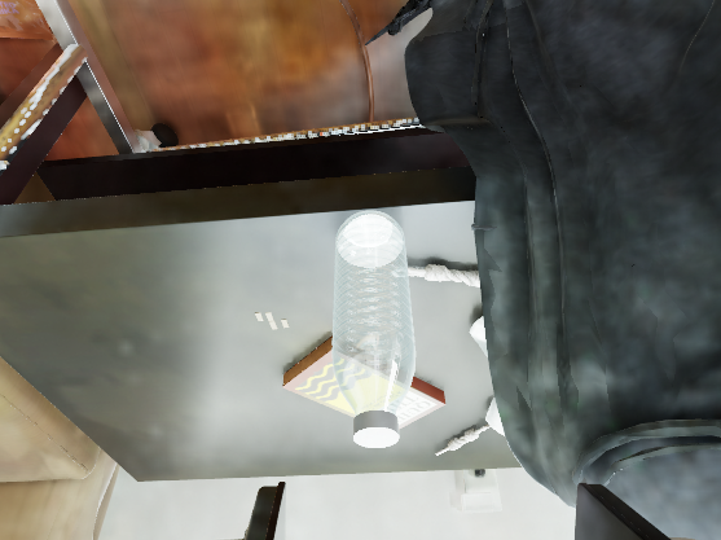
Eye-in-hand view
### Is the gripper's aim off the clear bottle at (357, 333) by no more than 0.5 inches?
No

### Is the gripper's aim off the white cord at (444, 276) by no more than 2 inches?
No

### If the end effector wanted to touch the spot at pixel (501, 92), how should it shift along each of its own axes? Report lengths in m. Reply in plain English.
The TCP reaches the spot at pixel (501, 92) after a tool-frame translation of 0.133 meters to the right, 0.228 meters up and 0.342 meters forward.

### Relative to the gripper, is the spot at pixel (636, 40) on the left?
No

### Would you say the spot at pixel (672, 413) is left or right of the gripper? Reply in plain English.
The side of the gripper that the spot at pixel (672, 413) is on is the right.

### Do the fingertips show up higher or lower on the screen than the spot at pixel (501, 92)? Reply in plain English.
In the image, the fingertips appear lower than the spot at pixel (501, 92).

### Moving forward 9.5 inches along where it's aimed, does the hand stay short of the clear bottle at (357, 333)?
No

